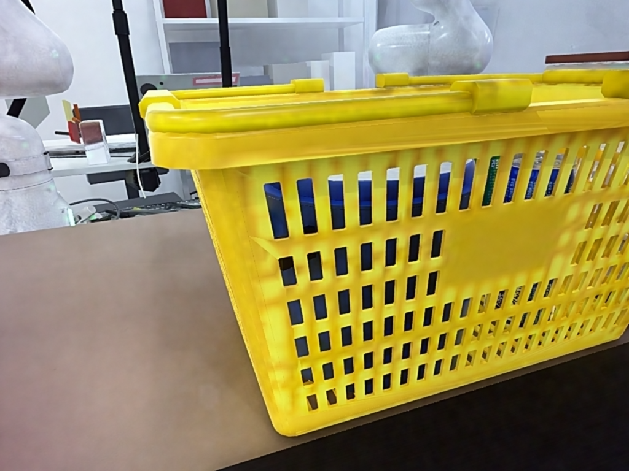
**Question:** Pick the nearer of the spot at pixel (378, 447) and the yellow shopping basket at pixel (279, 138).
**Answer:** the yellow shopping basket at pixel (279, 138)

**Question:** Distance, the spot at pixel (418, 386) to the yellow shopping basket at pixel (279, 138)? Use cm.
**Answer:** 19.1 cm

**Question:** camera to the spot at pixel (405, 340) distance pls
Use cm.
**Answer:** 24.0 cm

